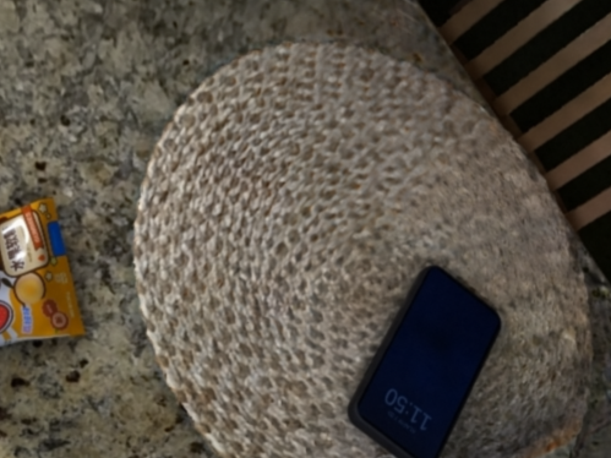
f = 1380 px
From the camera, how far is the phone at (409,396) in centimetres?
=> 95.1 cm.
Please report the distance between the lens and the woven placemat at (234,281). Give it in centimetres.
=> 93.4 cm.
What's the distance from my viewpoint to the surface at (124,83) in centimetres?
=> 95.6 cm.
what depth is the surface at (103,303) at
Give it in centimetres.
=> 88.8 cm.
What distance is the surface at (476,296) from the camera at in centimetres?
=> 101.0 cm.
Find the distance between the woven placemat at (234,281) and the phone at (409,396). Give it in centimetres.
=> 14.5 cm.
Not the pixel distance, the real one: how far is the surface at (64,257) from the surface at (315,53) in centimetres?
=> 27.5 cm.
